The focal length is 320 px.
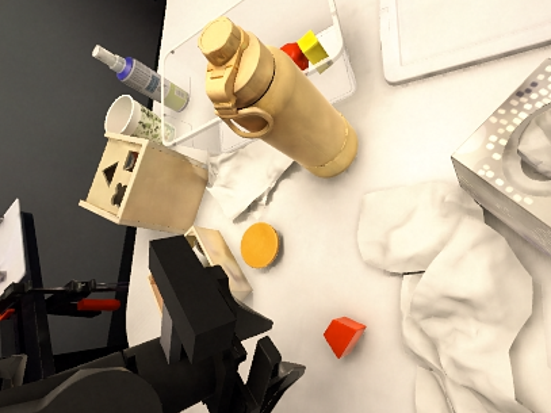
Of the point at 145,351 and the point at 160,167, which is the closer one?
the point at 145,351

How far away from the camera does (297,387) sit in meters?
0.446

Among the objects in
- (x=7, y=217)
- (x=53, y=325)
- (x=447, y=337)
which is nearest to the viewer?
(x=447, y=337)

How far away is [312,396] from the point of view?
17.01 inches

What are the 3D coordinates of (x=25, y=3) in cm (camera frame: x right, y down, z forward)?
(-109.7, -90.4, 147.6)

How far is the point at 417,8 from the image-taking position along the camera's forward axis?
444mm

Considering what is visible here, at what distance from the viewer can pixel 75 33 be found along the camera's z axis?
164.0 centimetres

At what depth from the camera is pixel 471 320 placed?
12.41 inches

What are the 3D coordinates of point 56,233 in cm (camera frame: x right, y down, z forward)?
(-97.0, 11.6, 152.7)

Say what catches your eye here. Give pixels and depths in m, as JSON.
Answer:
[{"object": "spray bottle", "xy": [138, 77], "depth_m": 0.624}, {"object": "white bin lid", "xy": [513, 10], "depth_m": 0.369}, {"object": "wooden shape sorter box", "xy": [164, 198], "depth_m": 0.566}, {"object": "red block", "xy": [340, 332], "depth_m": 0.386}, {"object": "crumpled paper towel", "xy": [489, 347], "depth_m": 0.302}]

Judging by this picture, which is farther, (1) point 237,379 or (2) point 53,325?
(2) point 53,325

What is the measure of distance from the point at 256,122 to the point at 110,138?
1.319 ft

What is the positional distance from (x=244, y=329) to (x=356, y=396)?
0.177 metres

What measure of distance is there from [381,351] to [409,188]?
0.207 m

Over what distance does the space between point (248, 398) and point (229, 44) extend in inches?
11.45

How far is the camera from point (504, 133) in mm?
250

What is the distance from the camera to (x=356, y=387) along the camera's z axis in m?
0.401

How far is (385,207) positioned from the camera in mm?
412
